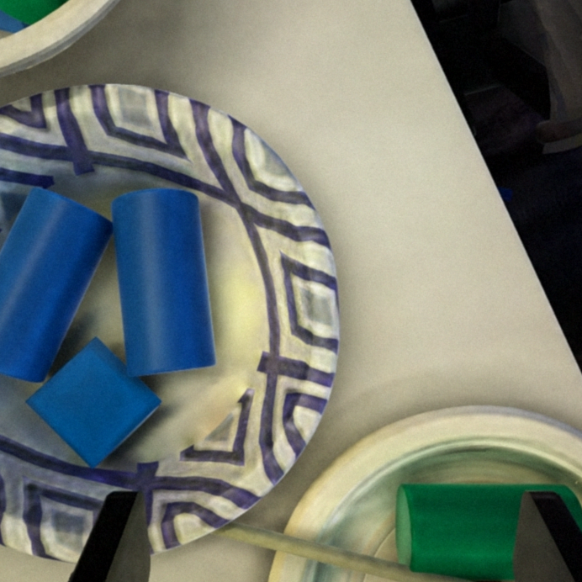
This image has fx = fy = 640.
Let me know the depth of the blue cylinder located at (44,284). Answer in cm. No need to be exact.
21 centimeters
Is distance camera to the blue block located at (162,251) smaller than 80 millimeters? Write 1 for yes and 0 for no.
0
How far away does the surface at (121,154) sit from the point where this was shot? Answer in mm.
223 millimeters
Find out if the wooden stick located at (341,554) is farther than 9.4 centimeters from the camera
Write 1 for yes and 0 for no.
1
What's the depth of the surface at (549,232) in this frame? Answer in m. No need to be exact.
1.04 meters
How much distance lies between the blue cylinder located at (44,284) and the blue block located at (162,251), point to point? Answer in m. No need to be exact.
0.04 meters
